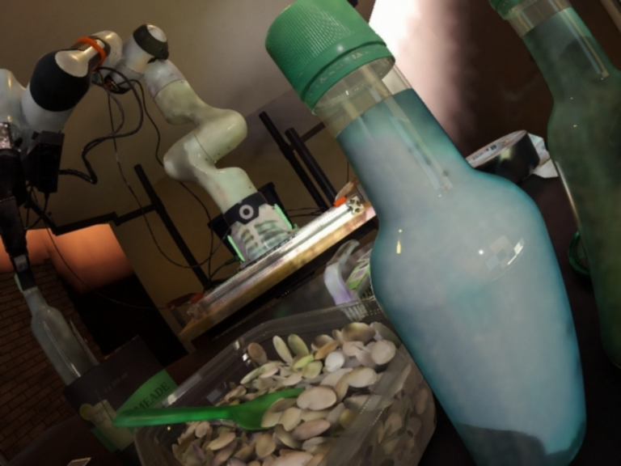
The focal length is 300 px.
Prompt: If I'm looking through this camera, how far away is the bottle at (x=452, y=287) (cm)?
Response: 5.0

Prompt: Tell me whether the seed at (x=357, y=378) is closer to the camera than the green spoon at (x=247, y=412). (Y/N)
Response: Y

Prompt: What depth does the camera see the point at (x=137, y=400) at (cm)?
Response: 23.9

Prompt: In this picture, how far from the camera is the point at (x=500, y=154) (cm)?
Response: 34.2

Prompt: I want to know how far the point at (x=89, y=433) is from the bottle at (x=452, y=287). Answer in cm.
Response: 71.8

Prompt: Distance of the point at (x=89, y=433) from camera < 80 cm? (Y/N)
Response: Y

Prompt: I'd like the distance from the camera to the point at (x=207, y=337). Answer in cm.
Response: 72.9

